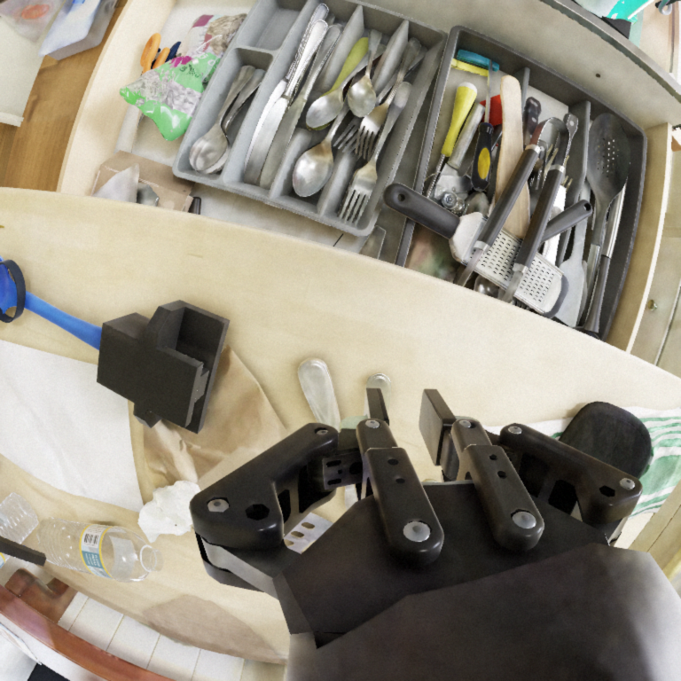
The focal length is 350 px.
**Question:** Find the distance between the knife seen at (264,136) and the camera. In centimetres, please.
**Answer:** 36.4

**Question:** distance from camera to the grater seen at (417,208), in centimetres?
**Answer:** 34.4

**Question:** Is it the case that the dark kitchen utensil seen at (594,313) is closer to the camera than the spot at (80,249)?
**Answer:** no

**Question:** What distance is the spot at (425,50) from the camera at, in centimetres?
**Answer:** 33.5

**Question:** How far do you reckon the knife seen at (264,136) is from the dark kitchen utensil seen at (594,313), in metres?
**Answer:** 0.486

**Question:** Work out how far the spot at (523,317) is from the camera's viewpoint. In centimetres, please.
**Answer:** 25.0

